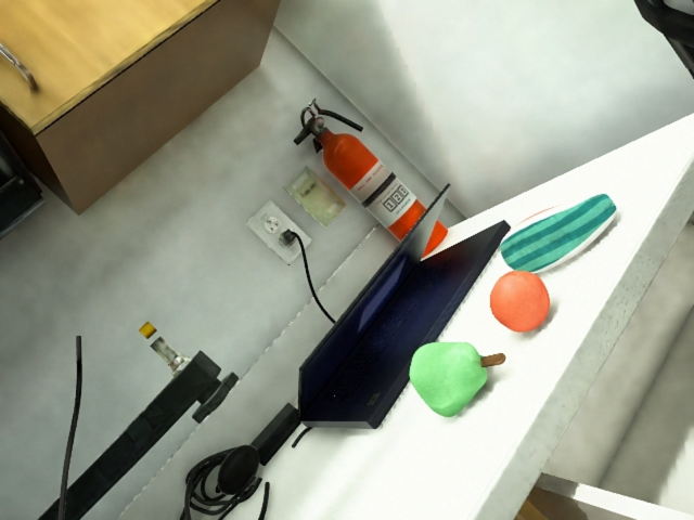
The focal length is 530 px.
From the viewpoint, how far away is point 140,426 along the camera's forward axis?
39.9 cm

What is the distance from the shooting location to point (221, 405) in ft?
2.951

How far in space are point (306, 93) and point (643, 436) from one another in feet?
2.801

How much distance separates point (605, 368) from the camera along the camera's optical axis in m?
0.536

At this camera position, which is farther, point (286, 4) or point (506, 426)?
point (286, 4)

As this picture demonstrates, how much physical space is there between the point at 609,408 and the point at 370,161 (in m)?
0.603

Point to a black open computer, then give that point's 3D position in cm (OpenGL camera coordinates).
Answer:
(393,329), at (6.6, -10.1, -75.6)

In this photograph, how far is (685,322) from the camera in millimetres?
581

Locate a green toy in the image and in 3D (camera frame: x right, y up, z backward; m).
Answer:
(440, 369), at (0.081, -0.095, -0.455)

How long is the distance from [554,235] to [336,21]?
0.617 metres

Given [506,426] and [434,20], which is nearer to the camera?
[506,426]

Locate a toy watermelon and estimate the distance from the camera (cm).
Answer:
[572, 229], 50.7 cm

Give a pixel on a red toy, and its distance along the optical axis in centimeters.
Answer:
(524, 312), 45.9 centimeters

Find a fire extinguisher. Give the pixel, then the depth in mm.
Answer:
(355, 177), 978 mm

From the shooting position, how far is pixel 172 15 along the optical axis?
2.113 feet

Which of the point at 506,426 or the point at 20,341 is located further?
the point at 20,341

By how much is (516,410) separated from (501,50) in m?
0.550

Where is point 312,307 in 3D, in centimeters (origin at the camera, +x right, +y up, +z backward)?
(-6.4, -8.8, -98.5)

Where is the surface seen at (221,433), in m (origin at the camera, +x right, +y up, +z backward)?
(-0.212, -0.295, -0.891)

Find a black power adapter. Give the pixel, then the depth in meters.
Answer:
[232,468], 0.767 meters

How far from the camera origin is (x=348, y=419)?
62.3 centimetres

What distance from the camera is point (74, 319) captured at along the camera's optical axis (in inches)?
34.05

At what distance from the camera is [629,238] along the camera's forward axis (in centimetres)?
47.2
